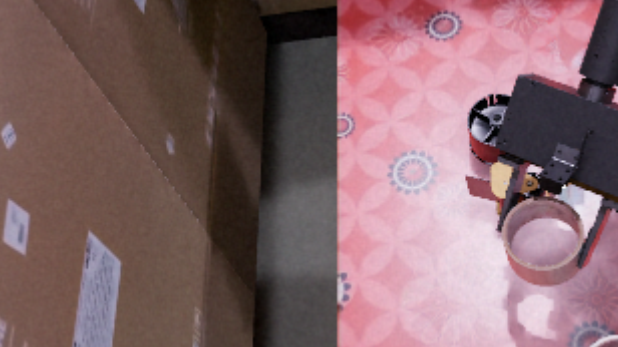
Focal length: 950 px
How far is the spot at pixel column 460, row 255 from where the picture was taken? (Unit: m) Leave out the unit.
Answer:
1.15
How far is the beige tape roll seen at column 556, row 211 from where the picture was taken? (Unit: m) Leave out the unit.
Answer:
1.04
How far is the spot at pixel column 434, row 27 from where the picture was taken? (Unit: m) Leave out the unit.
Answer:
1.32
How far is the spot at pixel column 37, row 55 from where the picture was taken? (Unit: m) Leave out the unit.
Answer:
1.05
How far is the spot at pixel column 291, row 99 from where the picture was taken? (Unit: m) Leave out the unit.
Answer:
2.23
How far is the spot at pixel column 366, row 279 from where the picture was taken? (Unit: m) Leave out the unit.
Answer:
1.16
